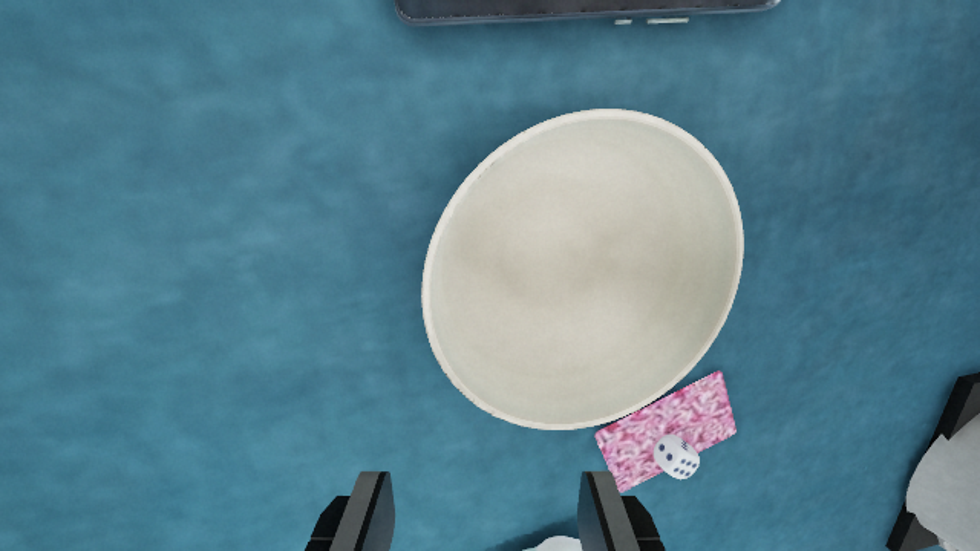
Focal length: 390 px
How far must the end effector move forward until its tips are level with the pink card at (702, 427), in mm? around 119 mm
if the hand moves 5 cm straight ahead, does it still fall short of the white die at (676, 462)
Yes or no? yes
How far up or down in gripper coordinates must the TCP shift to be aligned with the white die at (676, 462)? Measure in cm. down 9 cm
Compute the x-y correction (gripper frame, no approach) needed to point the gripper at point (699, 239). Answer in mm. right 83 mm and up 48 mm
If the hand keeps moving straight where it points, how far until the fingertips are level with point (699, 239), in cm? around 8 cm
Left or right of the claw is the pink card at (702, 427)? right
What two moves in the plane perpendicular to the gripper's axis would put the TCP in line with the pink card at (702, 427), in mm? right 132 mm and down 86 mm
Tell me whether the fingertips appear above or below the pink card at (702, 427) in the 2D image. below
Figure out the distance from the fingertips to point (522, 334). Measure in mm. around 90 mm
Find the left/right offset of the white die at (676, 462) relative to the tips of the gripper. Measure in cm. right 11 cm
